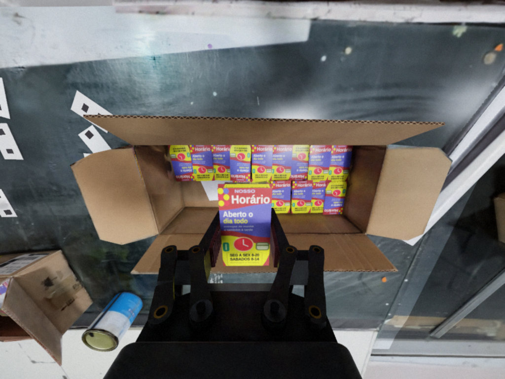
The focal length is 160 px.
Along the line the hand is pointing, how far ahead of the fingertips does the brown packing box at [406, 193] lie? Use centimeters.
~9.5 cm
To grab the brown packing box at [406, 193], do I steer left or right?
right
